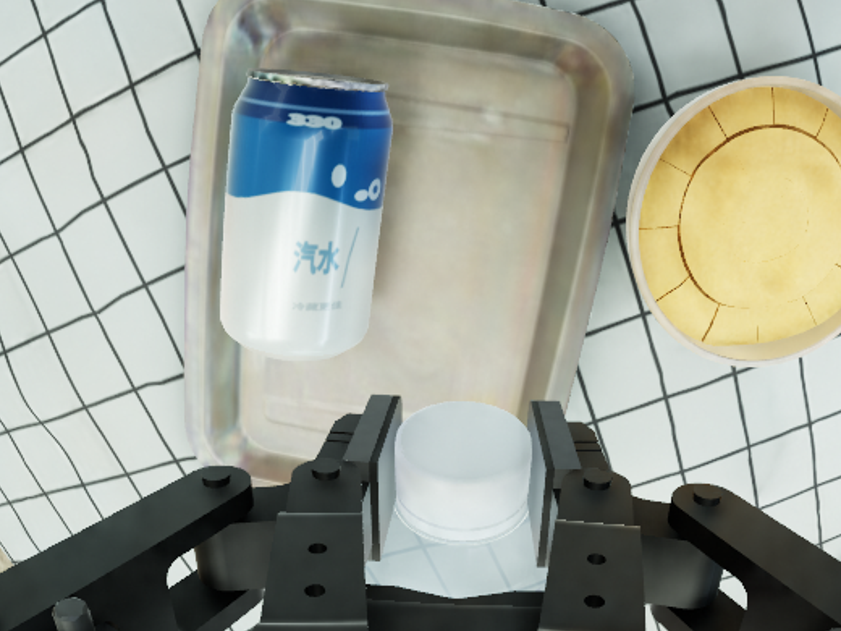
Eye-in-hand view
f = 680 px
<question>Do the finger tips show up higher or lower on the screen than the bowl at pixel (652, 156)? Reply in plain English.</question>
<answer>The finger tips are lower in the picture.</answer>
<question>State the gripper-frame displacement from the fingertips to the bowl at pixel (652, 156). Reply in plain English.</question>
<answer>To land the fingertips on the bowl at pixel (652, 156), translate the gripper 6.6 cm to the right, 6.3 cm up and 10.2 cm forward.</answer>
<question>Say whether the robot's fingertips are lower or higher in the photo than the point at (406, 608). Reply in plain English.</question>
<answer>The robot's fingertips are higher in the photo.</answer>
